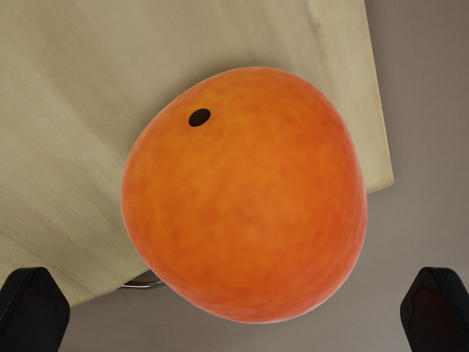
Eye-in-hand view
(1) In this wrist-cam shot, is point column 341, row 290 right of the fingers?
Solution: yes
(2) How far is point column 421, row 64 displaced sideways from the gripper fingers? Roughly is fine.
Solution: right 8 centimeters
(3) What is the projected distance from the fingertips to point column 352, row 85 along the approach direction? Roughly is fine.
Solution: 7 centimeters
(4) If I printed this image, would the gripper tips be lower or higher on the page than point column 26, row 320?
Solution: higher
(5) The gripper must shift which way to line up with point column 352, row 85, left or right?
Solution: right
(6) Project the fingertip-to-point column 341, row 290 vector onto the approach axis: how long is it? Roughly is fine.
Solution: 9 centimeters
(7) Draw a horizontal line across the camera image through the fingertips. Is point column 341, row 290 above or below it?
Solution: below
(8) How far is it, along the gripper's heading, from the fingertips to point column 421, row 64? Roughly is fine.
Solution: 9 centimeters
